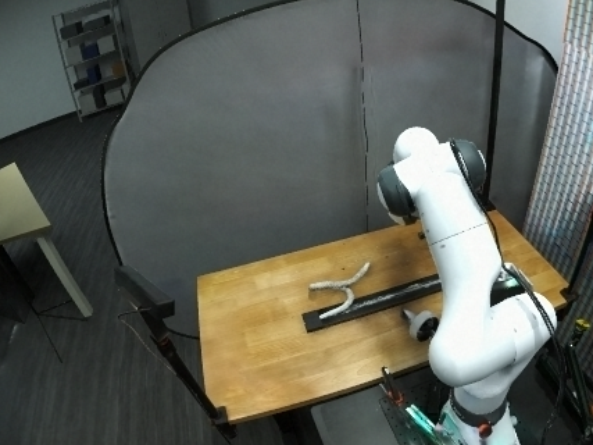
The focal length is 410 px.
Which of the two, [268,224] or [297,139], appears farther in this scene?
[268,224]

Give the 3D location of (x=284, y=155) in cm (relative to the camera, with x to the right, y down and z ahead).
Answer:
(-4.8, -24.0, 145.8)

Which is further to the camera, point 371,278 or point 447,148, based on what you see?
point 371,278

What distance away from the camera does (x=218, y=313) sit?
4.315 feet

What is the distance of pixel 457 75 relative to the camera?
4.392 ft

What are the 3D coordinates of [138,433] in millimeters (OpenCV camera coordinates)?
(-830, 1013, 1750)

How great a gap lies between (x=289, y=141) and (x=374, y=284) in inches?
22.71

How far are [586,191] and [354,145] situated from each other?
903 mm

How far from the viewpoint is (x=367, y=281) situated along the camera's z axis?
1.32 metres

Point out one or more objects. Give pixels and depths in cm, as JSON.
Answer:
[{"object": "black long rail", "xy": [431, 288], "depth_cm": 122.2}]

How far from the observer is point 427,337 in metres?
1.09

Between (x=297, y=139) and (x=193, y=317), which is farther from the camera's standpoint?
(x=193, y=317)

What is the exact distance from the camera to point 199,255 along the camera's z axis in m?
1.67

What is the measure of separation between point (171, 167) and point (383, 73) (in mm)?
819

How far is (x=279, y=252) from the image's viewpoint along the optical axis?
67.38 inches

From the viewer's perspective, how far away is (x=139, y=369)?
2.07 m

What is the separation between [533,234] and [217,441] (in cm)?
173.3

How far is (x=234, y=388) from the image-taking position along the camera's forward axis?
1.08 meters
